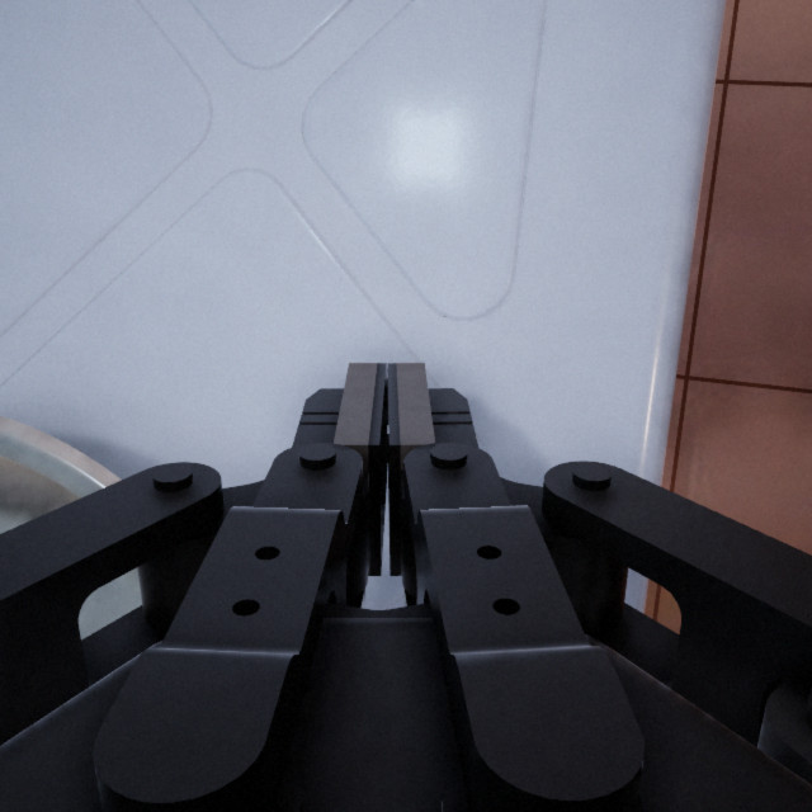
Question: Could you tell me the side and height adjustment to line the gripper up with the surface at (230, 458)?
Answer: Move 35 millimetres to the left and 21 millimetres down.

Question: In this wrist-cam shot, is the surface at (638, 39) on the left or the right side of the fingers?
Answer: Hmm, right.

Question: how much do we shift the wrist sideways to center the fingers on the surface at (619, 135)
Answer: Roughly 45 millimetres to the right.

Question: How far to go forward till I'm level with the surface at (619, 135)?
Answer: The surface at (619, 135) is 34 millimetres ahead.

